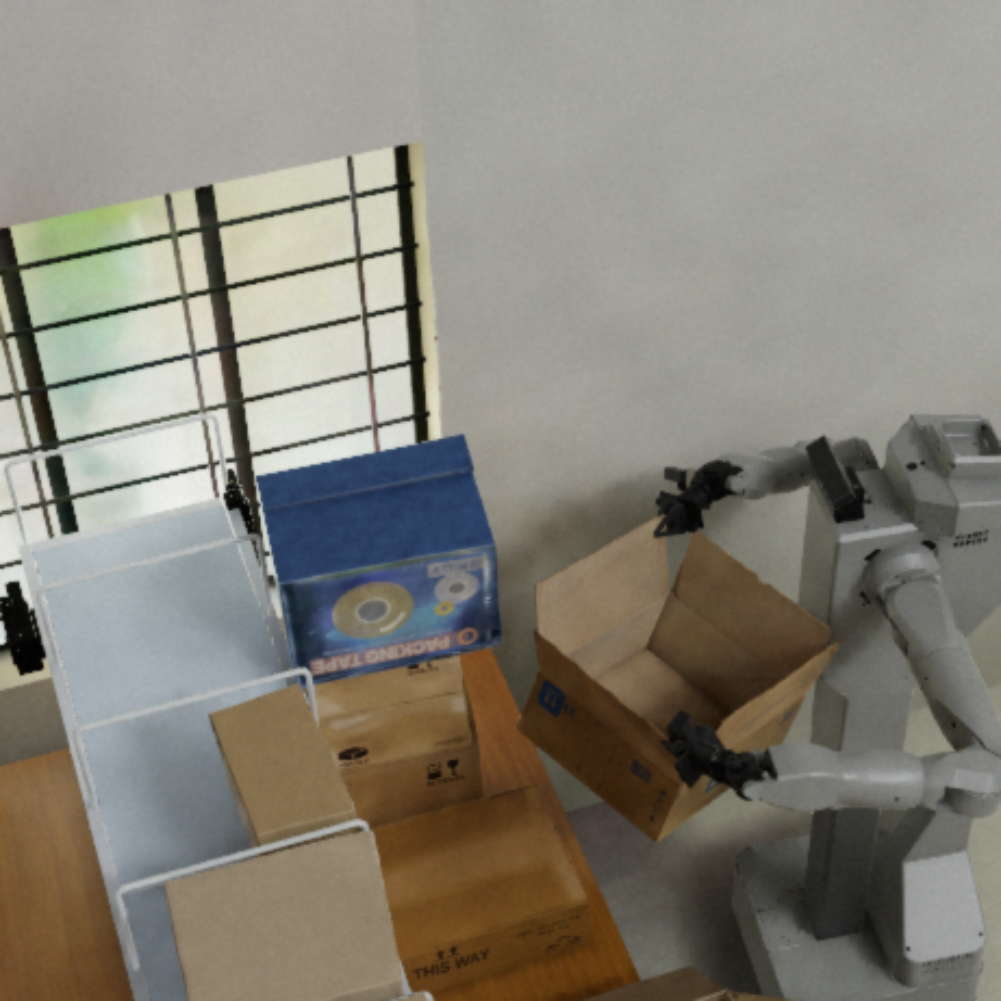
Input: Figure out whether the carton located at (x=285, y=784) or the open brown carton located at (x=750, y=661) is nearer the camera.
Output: carton
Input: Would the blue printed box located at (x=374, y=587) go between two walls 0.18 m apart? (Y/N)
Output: N
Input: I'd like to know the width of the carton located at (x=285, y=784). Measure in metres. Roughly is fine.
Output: 0.2
